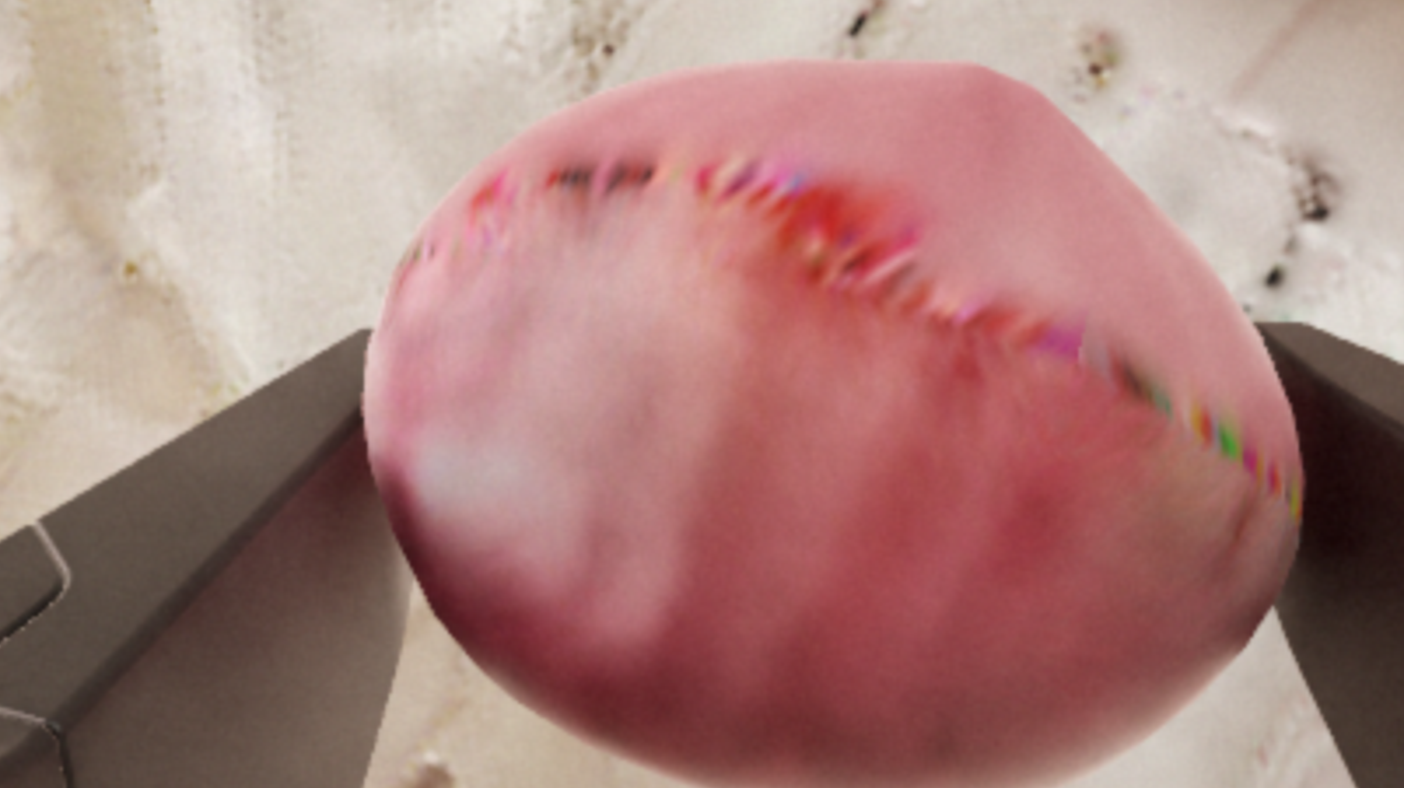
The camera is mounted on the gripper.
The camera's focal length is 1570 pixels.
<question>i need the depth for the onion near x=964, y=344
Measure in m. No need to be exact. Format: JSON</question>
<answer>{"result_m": 0.07}</answer>
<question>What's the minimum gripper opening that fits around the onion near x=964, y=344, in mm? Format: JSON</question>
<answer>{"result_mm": 43}</answer>
